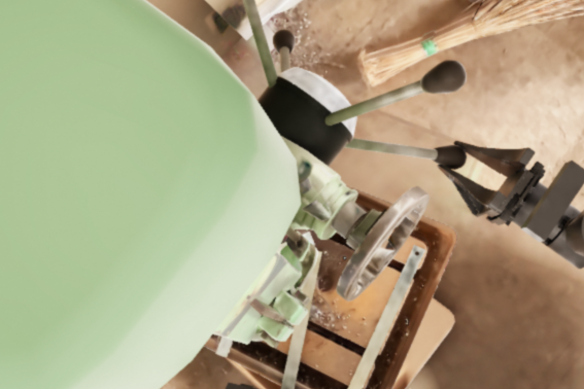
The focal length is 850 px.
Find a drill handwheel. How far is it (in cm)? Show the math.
Position in the image: (369, 254)
Edges: (336, 291), (416, 186)
Size in pixels = sqrt((416 - 336)^2 + (291 - 186)^2) = 132 px
Actual size ≈ 12.9 cm
Depth = focal length * actual size / size in pixels = 850 * 12.9 / 132 = 83.1 cm
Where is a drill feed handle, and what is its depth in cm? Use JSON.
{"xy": [320, 132], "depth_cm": 90.0}
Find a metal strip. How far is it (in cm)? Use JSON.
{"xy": [398, 289], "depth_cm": 131.5}
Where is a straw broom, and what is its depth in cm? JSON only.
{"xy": [390, 64], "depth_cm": 220.3}
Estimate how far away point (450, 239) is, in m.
1.331
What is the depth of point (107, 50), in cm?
47.8
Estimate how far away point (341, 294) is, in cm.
83.3
